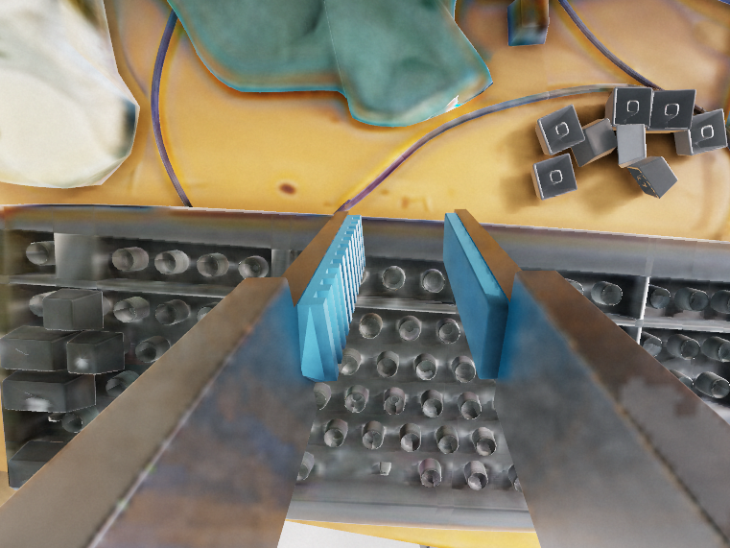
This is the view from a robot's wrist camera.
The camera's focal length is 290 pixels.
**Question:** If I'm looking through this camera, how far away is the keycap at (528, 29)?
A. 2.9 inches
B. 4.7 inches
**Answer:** B.

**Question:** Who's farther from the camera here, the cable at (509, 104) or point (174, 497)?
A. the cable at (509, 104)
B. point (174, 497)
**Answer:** A.

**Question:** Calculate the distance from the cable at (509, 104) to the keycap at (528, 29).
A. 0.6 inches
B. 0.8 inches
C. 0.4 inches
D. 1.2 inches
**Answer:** D.

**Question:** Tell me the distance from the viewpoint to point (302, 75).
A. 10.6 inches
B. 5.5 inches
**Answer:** B.

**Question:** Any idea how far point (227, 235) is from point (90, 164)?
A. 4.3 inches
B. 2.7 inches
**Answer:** B.

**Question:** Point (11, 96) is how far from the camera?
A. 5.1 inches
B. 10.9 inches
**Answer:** A.

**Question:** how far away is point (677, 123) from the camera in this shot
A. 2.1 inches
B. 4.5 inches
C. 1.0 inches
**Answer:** B.

